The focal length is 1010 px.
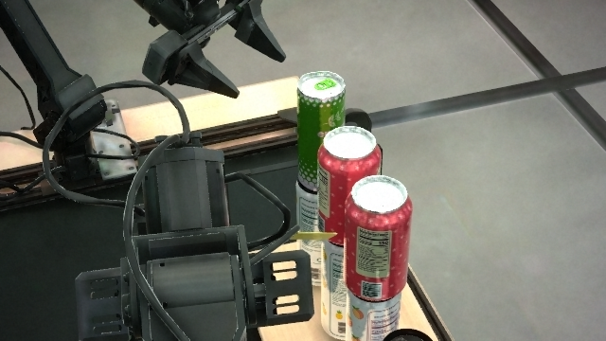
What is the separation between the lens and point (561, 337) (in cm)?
234.5

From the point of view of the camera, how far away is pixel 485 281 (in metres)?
2.486

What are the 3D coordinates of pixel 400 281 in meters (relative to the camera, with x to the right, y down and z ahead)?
(0.098, 0.112, 1.018)

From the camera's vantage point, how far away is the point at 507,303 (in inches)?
95.65

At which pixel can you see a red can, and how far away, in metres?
[384, 217], 0.957 metres

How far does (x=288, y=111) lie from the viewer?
158.6cm

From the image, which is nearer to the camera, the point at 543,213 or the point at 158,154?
the point at 158,154

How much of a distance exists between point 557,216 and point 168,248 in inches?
84.73

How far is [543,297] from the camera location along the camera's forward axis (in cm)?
244.3

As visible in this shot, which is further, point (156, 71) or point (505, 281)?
point (505, 281)

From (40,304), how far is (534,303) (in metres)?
1.445

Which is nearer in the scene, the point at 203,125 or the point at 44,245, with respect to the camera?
the point at 44,245

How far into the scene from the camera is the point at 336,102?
42.71 inches

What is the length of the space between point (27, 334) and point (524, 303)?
4.794ft

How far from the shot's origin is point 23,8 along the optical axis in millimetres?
1353

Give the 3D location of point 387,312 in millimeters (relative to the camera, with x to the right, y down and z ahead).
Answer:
(87, 146, 1043)

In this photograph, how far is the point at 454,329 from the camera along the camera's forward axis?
2.369m

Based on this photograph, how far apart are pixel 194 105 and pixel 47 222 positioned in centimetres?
33.7
